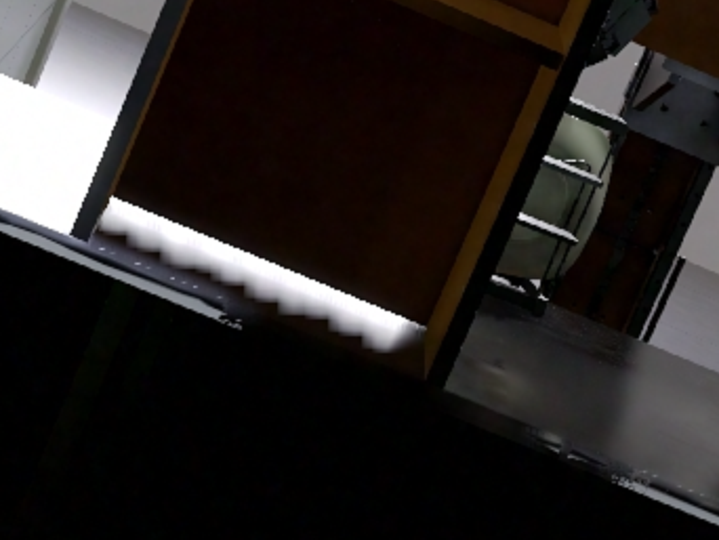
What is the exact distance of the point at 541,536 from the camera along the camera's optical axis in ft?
9.87

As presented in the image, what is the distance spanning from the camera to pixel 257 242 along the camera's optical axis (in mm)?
3077

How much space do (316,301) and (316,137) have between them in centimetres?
15.5

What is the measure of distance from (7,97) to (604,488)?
764mm

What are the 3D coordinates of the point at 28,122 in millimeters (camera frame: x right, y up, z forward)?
(-328, 146, 3256)

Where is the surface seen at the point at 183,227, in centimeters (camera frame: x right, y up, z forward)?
(-16.6, 4.0, 309.8)

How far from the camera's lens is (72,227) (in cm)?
288.8

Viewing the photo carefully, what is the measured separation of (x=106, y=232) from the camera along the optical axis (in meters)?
2.96

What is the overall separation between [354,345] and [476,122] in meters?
0.26

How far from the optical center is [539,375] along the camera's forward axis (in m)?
3.12

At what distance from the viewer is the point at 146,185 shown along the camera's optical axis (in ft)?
10.07

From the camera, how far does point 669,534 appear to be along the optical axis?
3.01 m

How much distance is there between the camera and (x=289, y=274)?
309.4 centimetres

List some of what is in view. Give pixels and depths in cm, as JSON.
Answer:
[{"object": "dark grey rack", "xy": [522, 301], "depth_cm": 336.3}]

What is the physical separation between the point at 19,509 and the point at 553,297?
2.967 feet
